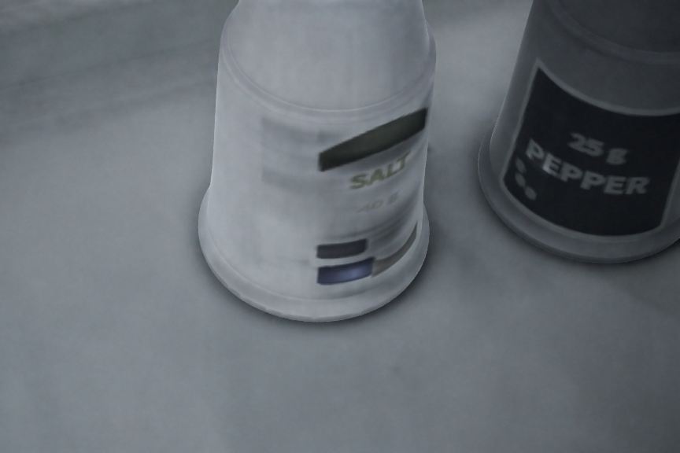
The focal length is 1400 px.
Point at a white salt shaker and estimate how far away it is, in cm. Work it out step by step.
Position in the image: (354, 190)
Endpoints: (213, 154), (425, 163)
Size in the image = √((425 − 213)² + (163 − 154)²) = 212 px
Physical size ≈ 3.9 cm
Depth = focal length × physical size ÷ size in the image = 1400 × 3.9 ÷ 212 = 25.8 cm
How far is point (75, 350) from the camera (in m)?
0.265
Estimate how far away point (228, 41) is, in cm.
24.3
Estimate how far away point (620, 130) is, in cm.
25.7
